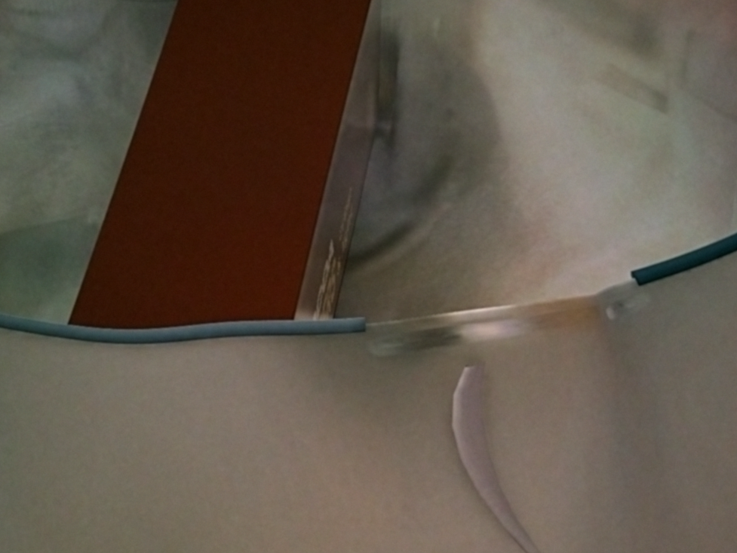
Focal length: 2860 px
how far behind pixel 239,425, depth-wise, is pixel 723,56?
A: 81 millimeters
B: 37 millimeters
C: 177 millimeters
C
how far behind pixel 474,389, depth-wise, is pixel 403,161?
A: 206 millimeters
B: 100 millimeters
A
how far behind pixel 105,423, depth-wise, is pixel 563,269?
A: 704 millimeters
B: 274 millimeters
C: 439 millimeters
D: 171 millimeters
D
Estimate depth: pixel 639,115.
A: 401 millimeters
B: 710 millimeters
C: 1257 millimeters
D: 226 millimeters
B
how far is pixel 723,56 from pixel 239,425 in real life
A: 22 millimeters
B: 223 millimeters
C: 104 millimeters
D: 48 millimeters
B
